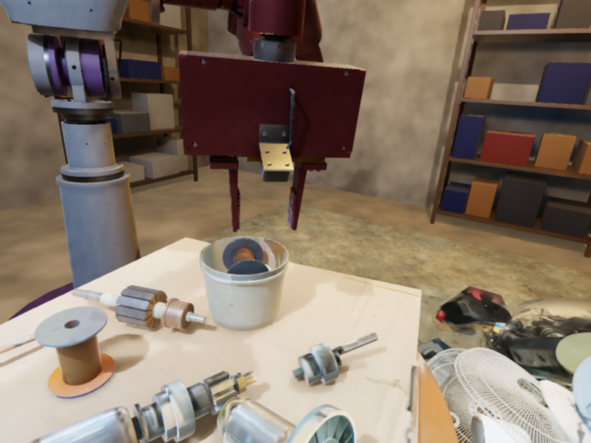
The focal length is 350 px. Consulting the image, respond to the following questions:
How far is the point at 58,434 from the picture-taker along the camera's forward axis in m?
0.248

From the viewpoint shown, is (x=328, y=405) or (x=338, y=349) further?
(x=338, y=349)

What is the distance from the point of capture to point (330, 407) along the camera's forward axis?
0.248 meters

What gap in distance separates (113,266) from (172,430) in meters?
0.712

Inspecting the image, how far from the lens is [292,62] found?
310 mm

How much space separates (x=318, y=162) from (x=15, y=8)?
2.234 ft

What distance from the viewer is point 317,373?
0.356 m

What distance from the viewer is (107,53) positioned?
2.449 feet

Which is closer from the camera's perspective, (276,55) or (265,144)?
(276,55)

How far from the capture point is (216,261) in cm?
48.7

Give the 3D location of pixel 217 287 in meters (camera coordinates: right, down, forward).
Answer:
(-0.092, 0.078, 0.417)

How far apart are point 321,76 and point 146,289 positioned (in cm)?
31.8

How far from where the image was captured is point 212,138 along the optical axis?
315 millimetres

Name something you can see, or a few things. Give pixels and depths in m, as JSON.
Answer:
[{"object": "grey motor rotor", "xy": [135, 298], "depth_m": 0.418}, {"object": "metal shaft", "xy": [322, 361], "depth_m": 0.356}, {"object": "long armature", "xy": [168, 419], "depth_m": 0.280}]

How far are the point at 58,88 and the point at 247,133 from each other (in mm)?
667

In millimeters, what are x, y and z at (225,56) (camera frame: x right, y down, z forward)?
(-60, -140, 299)

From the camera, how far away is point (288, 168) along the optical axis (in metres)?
0.311

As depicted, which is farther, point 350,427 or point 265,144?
point 265,144
